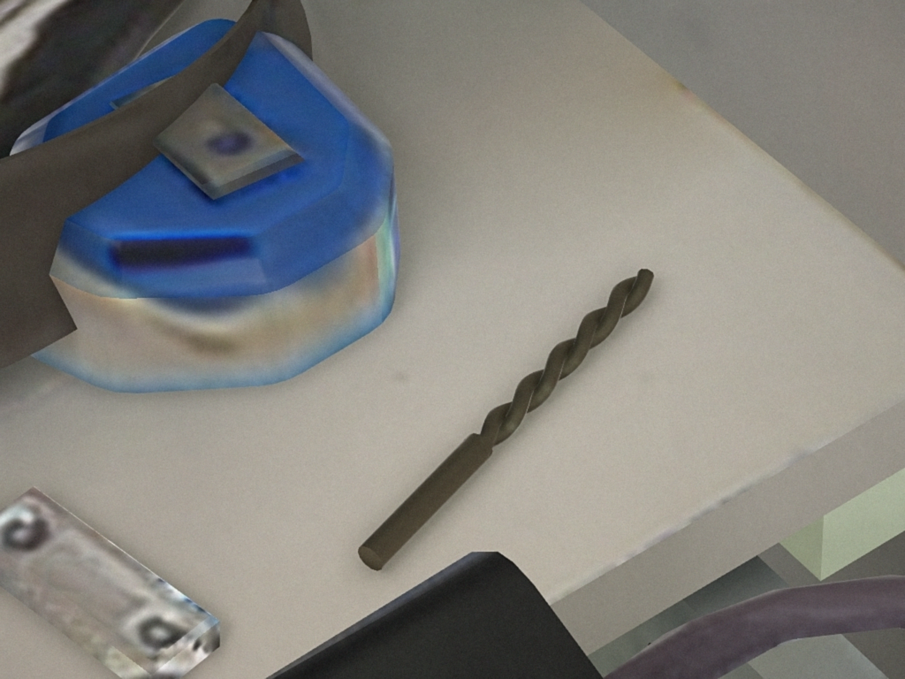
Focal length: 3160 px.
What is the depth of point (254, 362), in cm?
54.9
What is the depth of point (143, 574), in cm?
51.6
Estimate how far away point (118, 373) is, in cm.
55.1
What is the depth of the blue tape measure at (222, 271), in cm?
56.0
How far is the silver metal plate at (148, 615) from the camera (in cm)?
52.7
